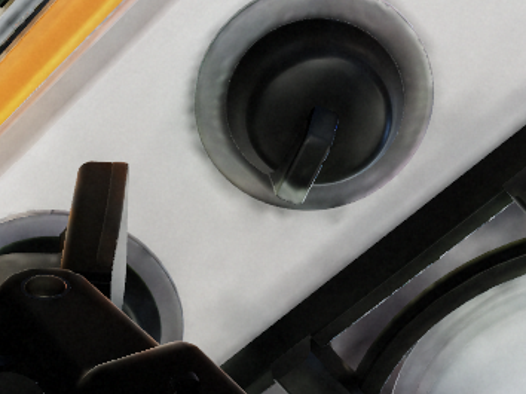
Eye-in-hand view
[request] Does the width of the stove knob seen at (280, 100) exceed 2 cm?
[reply] Yes.
[request] Distance of the stove knob seen at (280, 100) from the lens (cm)? Just the number.
[reply] 20.9
